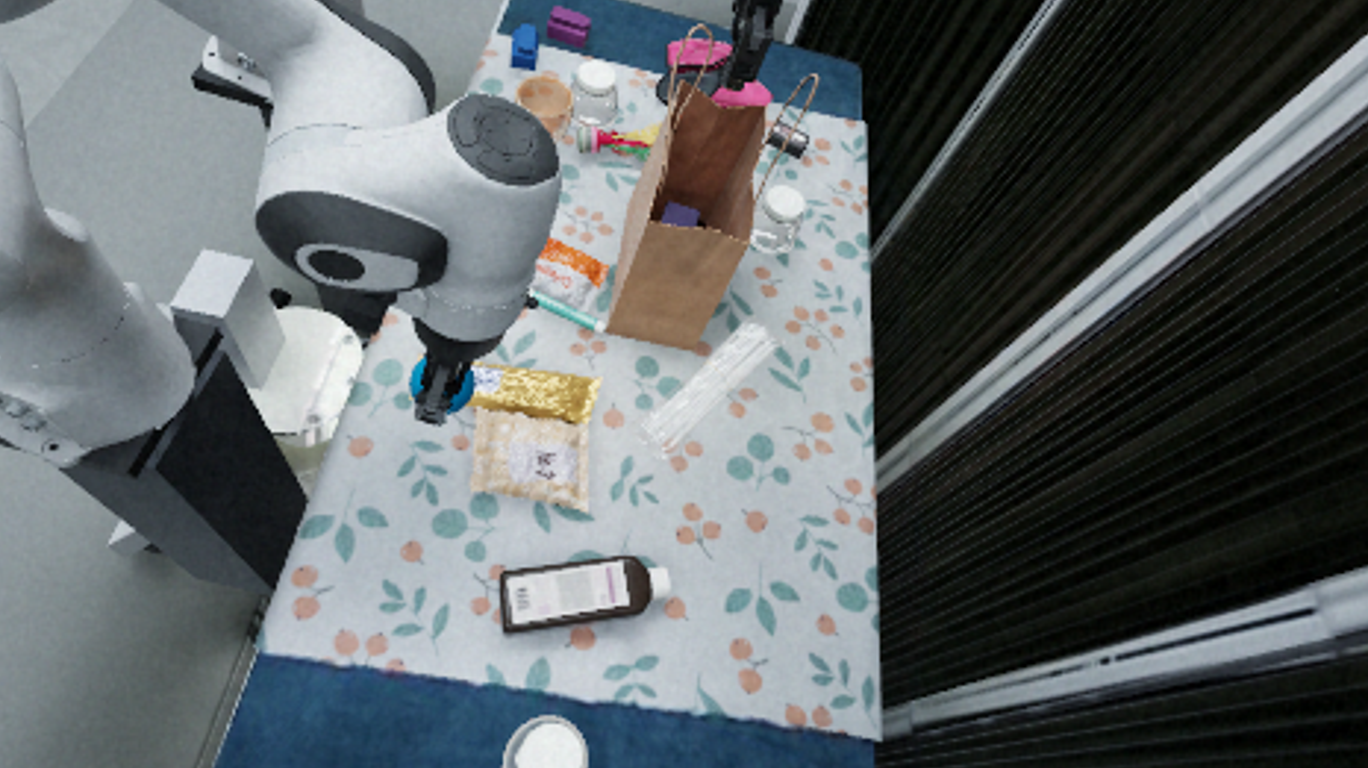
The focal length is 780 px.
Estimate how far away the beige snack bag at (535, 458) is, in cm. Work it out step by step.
True size ≈ 12.5 cm
Edges: (473, 447), (588, 468)
Apparent size = √((588 - 473)² + (468 - 447)²) = 117 px
Depth = focal length × true size / apparent size = 780 × 12.5 / 117 = 83.3 cm
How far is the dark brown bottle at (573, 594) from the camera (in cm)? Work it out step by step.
True size ≈ 15.0 cm
Edges: (500, 605), (653, 583)
Apparent size = √((653 - 500)² + (605 - 583)²) = 155 px
Depth = focal length × true size / apparent size = 780 × 15.0 / 155 = 75.5 cm
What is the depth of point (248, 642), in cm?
133.6
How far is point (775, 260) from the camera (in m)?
1.079
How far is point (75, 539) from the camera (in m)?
1.361
